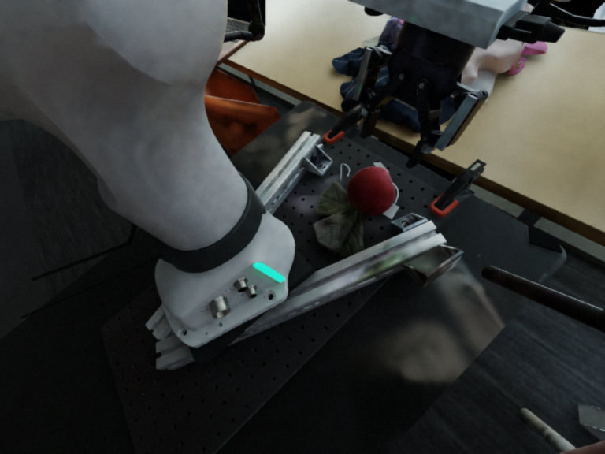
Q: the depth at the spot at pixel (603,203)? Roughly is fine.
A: From the viewpoint of this photo, the spot at pixel (603,203) is 0.40 m away.
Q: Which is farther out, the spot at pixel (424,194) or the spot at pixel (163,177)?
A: In terms of distance to the camera, between the spot at pixel (424,194) and the spot at pixel (163,177) the larger belongs to the spot at pixel (424,194).
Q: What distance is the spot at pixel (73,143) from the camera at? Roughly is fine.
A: Measured from the camera, the spot at pixel (73,143) is 0.14 m away.
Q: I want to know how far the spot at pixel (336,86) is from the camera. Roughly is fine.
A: From the viewpoint of this photo, the spot at pixel (336,86) is 0.70 m away.
